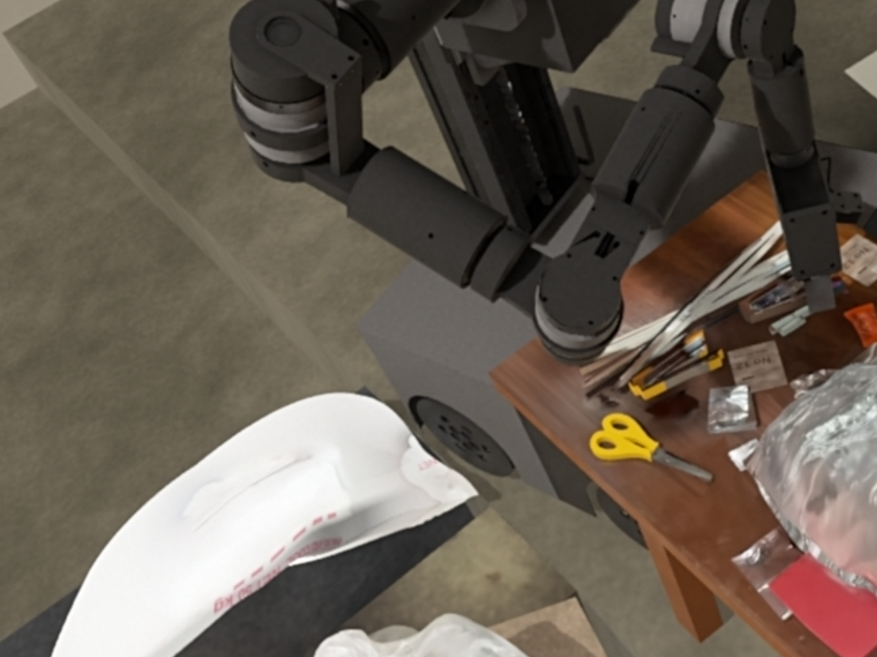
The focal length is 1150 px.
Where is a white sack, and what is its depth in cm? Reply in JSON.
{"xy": [128, 630], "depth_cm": 150.1}
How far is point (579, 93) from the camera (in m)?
1.811
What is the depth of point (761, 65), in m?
0.940
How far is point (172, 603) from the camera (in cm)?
150.5
